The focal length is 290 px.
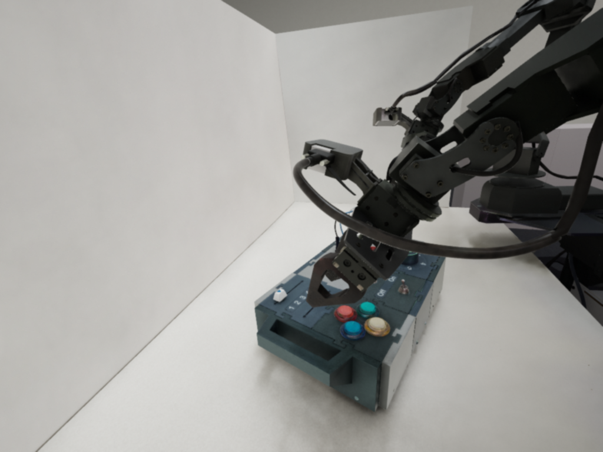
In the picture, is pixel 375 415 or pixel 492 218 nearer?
pixel 375 415

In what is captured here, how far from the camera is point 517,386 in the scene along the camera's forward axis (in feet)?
1.265

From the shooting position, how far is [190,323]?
53.7 cm

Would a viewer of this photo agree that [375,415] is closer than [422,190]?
No

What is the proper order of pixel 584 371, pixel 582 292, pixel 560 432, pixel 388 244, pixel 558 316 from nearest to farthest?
pixel 388 244 → pixel 560 432 → pixel 584 371 → pixel 558 316 → pixel 582 292

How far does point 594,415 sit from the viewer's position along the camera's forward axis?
0.346 meters

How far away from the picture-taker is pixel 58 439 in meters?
0.352

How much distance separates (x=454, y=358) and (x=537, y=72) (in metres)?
0.401

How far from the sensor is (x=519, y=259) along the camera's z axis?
68.8cm

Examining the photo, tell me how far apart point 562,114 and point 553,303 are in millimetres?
512

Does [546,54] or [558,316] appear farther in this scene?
[558,316]

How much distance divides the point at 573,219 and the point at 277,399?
1.242 ft

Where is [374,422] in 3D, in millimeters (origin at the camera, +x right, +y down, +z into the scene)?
(90, 243, 352)

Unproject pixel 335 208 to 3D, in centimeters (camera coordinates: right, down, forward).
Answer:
(2.0, -1.0, 16.4)

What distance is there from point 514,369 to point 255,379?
375mm

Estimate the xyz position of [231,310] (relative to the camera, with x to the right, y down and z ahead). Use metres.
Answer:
(-0.140, 0.168, 0.567)

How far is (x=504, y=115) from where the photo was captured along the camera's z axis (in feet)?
0.638

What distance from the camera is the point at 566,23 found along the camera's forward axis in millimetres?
599

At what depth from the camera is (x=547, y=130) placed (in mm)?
193

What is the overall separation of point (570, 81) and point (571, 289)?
76.6cm

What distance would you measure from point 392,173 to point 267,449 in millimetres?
337

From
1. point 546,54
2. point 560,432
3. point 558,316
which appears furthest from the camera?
point 558,316

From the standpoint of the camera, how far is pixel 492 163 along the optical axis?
0.205m
